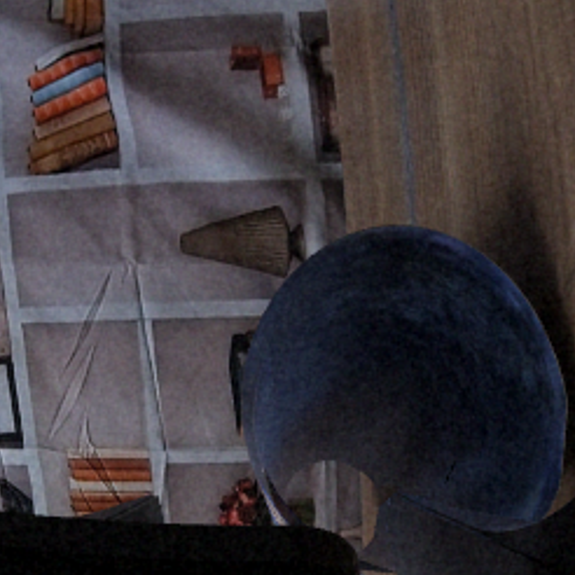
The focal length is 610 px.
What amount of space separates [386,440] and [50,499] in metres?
0.464

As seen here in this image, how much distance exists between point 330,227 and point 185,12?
0.292 m

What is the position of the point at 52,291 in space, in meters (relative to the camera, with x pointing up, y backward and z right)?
(-0.005, -0.662, -0.267)

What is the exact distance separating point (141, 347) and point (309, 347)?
1.420 ft

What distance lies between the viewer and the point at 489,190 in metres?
0.253

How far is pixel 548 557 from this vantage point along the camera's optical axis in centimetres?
6.8

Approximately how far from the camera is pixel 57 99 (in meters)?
0.636

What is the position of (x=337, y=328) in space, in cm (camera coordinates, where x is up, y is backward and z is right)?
(-1.9, -27.9, 2.3)

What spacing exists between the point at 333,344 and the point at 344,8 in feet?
1.141

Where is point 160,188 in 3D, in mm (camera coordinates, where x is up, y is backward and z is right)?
(109, -657, -140)

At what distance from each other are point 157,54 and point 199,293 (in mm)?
268

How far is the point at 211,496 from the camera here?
699 millimetres

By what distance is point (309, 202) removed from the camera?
64.8 centimetres

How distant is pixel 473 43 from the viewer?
0.245m

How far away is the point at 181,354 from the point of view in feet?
2.226

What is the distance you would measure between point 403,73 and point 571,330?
0.224 m

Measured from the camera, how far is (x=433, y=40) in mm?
295

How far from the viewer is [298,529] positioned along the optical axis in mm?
38
